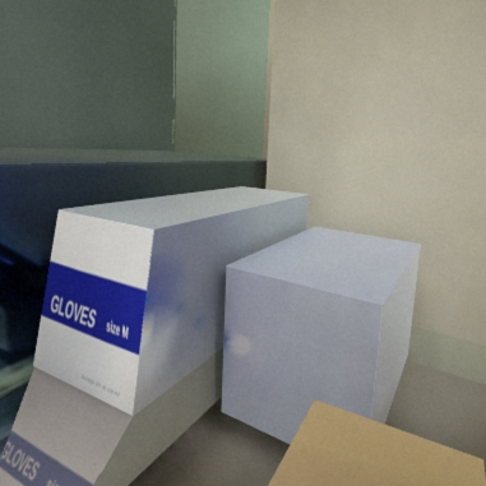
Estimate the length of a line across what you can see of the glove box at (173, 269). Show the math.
True span: about 14.3 cm
Edge pixels: (152, 401), (186, 193)
Span in the image = sqrt((186 - 152)^2 + (401 - 193)^2) = 211 px
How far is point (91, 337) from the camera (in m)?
0.20
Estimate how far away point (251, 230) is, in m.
0.27
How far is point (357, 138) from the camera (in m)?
0.40
